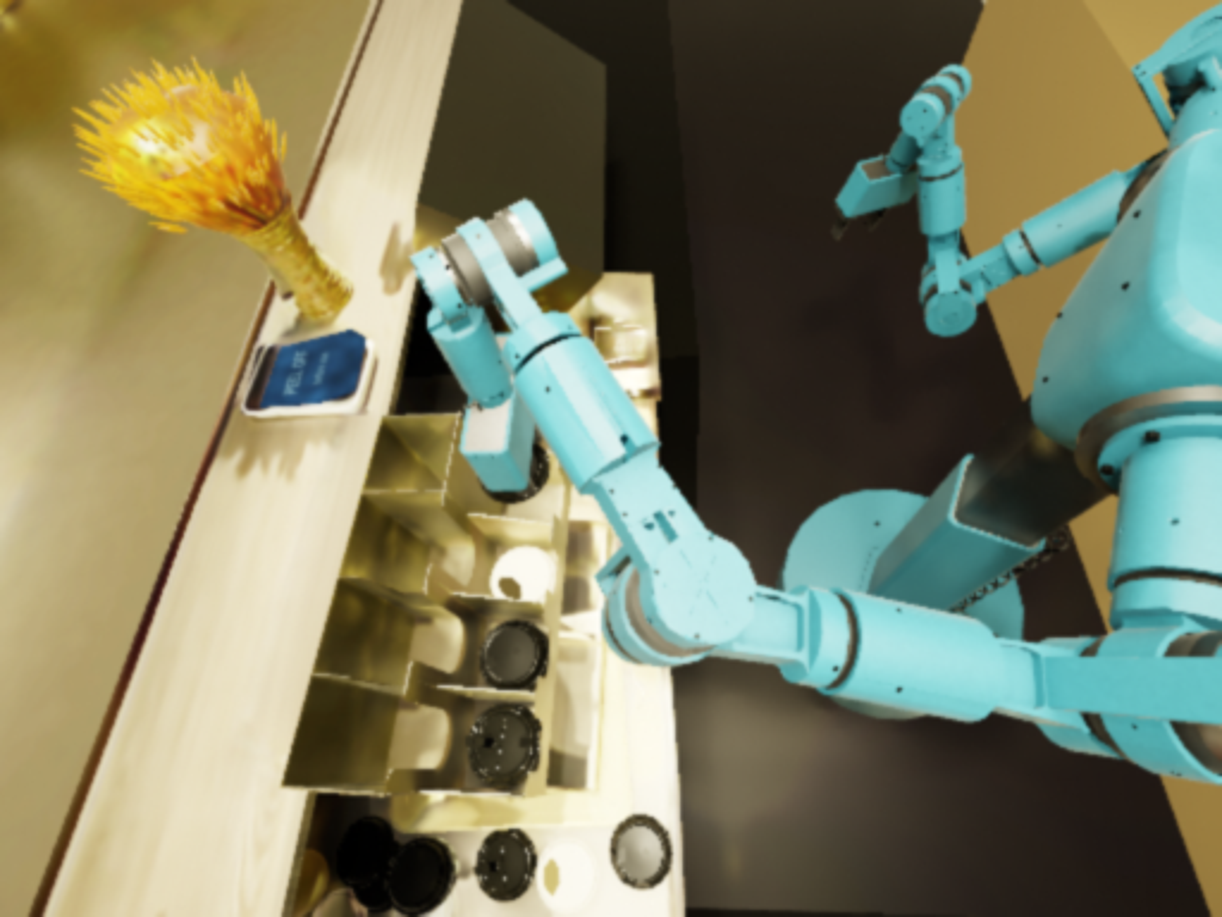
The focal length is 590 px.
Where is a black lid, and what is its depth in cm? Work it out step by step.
Position in the image: (411, 884)
Edges: (386, 876), (451, 876)
Size in the image = 451 - 386 = 65 px
True size ≈ 8.8 cm
Distance from the camera = focal length * true size / size in the image = 590 * 8.8 / 65 = 79.9 cm
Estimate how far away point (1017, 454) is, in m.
0.788
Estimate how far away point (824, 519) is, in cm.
157.7
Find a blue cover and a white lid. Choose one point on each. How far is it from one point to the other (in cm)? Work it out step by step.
Blue cover: pixel (328, 373), depth ≈ 88.4 cm
White lid: pixel (564, 863), depth ≈ 83.1 cm
Gap across the image ≈ 78.7 cm
Depth gap = 88.4 - 83.1 = 5.3 cm
Straight-line distance = sqrt(gap across the image^2 + depth gap^2) = sqrt(78.7^2 + 5.3^2) = 78.9 cm
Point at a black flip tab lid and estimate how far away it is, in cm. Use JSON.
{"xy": [490, 755], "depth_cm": 69.2}
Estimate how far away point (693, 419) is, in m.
1.453
